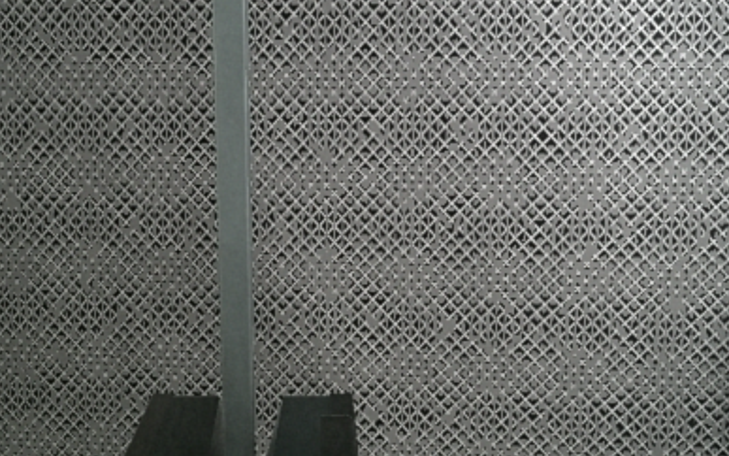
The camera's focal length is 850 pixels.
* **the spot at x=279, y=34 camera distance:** 24.4 cm.
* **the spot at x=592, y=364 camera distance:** 26.2 cm.
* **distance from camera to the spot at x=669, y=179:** 24.8 cm.
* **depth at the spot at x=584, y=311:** 25.8 cm.
